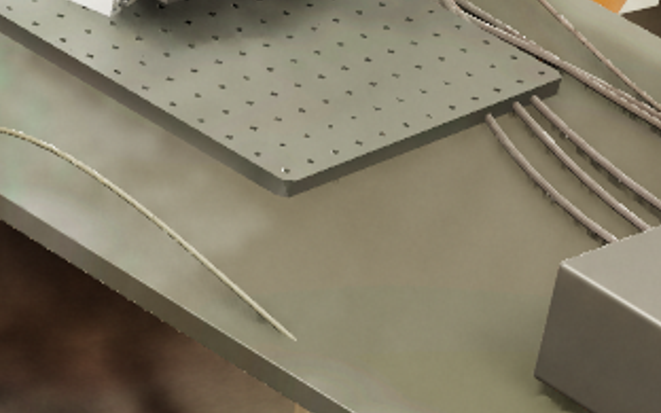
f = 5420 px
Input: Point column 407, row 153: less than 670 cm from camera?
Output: yes
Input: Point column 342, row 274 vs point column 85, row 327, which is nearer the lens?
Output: point column 342, row 274
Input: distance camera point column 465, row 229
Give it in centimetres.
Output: 352 cm
